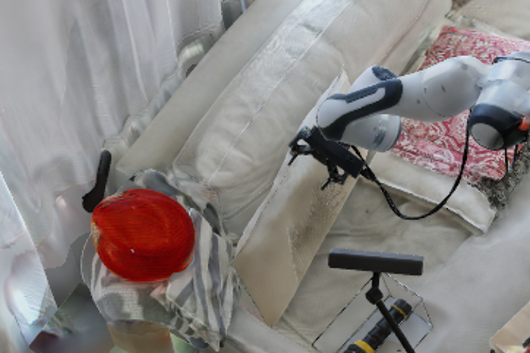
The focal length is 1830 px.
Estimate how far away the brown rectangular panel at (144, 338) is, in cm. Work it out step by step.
True span ≈ 14.9 cm
Edge pixels: (109, 330), (173, 346)
Span in the image = √((173 − 109)² + (346 − 330)²) = 66 px
Distance from the camera = focal length × true span / span in the image = 1830 × 14.9 / 66 = 413.1 cm
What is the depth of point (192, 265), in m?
4.079
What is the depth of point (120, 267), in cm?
403.6
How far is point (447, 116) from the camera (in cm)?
363.5
